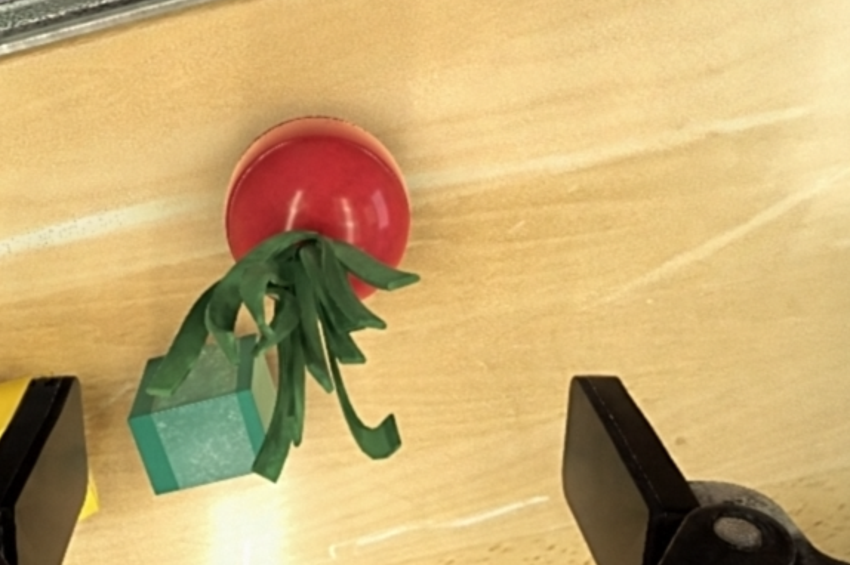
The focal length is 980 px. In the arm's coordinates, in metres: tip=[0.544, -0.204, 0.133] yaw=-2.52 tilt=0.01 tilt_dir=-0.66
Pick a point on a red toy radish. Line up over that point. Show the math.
Red toy radish: at (329, 247)
Going straight down, the gripper lands at: (316, 261)
Gap right in the image ≈ 0.003 m
Gap up in the image ≈ 0.006 m
Image right, in the arm's axes = (cos(yaw), sin(yaw)) = (cos(-2.52), sin(-2.52)) = (-0.813, -0.582)
Image up, in the arm's axes = (-sin(yaw), cos(yaw)) = (0.582, -0.813)
Move = gap right × image right + gap up × image up = 0.003 × (-0.813, -0.582) + 0.006 × (0.582, -0.813) = (0.001, -0.007) m
Goal = tip + move = (0.544, -0.204) + (0.001, -0.007) = (0.545, -0.211) m
Distance to move = √(0.001² + (-0.007)²) = 0.007 m
Already lined up (within 0.02 m)? 0.007 < 0.02, so yes
